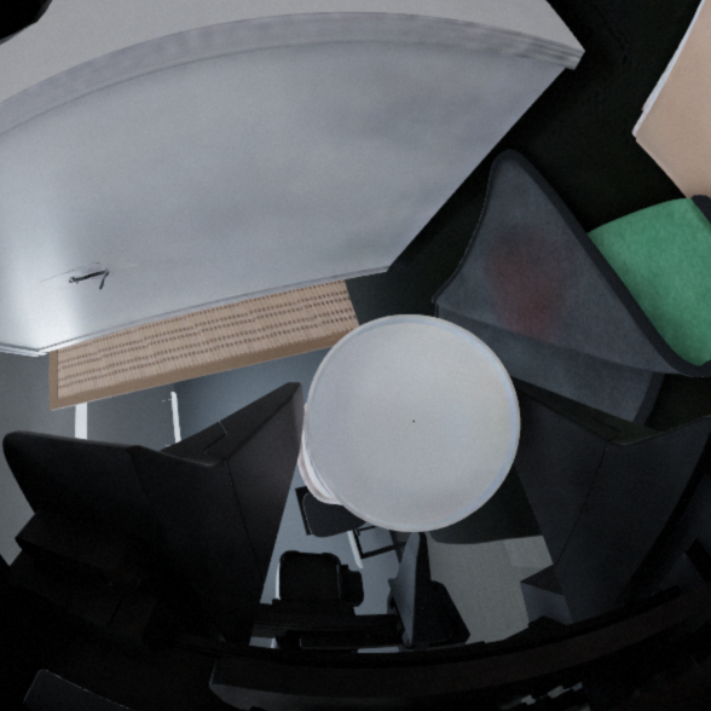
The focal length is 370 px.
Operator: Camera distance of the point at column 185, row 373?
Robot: 0.962 meters.
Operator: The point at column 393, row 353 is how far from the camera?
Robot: 0.091 meters.
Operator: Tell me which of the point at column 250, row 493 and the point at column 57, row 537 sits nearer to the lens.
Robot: The point at column 57, row 537.
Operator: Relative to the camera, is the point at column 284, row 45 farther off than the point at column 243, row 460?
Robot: Yes.
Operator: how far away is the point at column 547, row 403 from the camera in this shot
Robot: 0.080 meters.
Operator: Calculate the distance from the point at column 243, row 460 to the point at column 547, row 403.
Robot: 0.068 meters.
